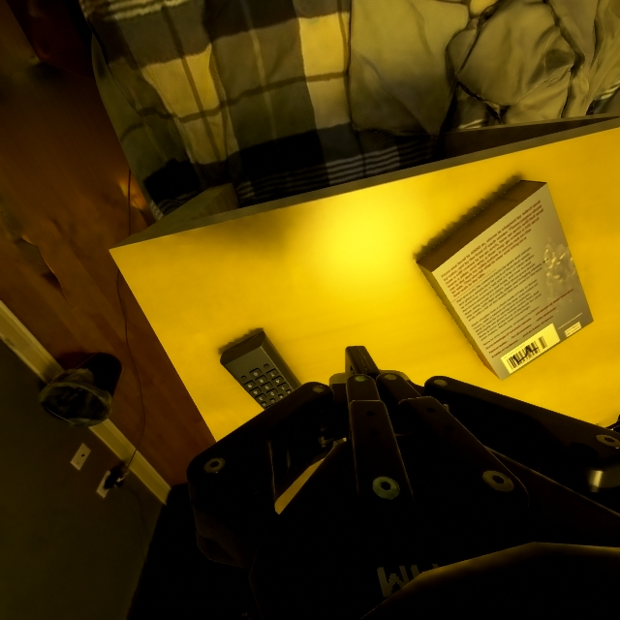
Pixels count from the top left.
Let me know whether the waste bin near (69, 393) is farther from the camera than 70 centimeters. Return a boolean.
True
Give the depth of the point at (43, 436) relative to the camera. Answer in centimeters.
138.0 centimeters or so.
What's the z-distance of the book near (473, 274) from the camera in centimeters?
That's 25.8 centimeters.
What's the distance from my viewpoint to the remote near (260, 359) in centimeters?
Estimated at 28.1 centimeters.
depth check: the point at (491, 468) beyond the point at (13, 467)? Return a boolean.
False
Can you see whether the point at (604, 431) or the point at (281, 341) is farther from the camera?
It's the point at (281, 341).
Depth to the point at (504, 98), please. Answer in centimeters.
Roughly 52.3 centimeters from the viewpoint.
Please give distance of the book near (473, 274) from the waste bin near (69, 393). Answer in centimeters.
Best guess: 173.7 centimeters.
